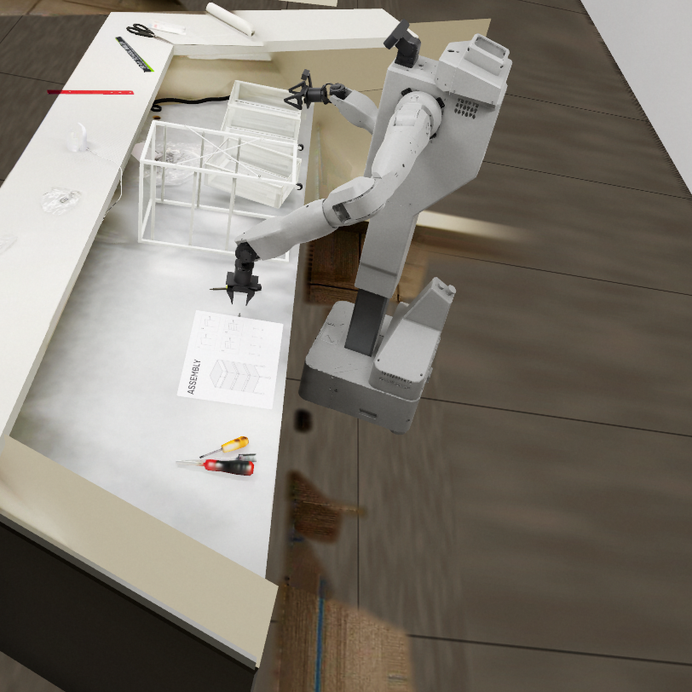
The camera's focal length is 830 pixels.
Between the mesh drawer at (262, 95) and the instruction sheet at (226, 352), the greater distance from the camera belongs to the mesh drawer.
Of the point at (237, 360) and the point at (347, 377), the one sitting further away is the point at (347, 377).
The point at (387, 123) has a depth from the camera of 2.85 meters.
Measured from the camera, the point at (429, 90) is 2.74 meters away.
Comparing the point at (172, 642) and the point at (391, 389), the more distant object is the point at (391, 389).
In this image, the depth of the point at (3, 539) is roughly 2.11 meters.
